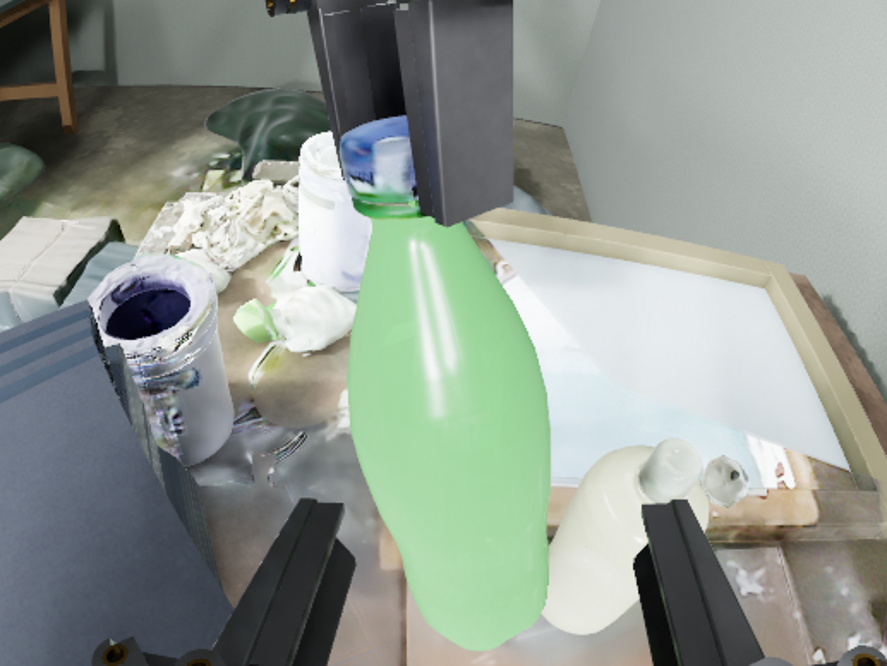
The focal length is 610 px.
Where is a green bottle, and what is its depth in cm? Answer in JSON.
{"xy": [450, 385], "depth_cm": 17.8}
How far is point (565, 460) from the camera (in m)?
0.576
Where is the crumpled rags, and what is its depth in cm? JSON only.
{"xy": [235, 244], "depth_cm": 65.1}
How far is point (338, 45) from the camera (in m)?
0.144
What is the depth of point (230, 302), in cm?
62.1
